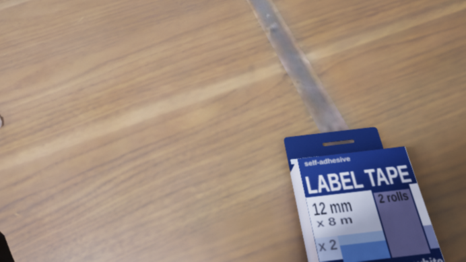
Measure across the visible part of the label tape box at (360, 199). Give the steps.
True size ≈ 8.3 cm
Endpoints: (298, 212), (419, 188)
Apparent size = √((419 - 298)² + (212 - 188)²) = 123 px
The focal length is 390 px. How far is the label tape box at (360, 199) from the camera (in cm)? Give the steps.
Distance = focal length · true size / apparent size = 390 · 8.3 / 123 = 26.3 cm
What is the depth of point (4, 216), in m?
0.311
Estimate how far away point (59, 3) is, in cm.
40.6
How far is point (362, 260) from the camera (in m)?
0.250
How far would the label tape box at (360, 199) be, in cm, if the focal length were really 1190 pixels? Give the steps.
Distance = focal length · true size / apparent size = 1190 · 8.3 / 123 = 80.3 cm
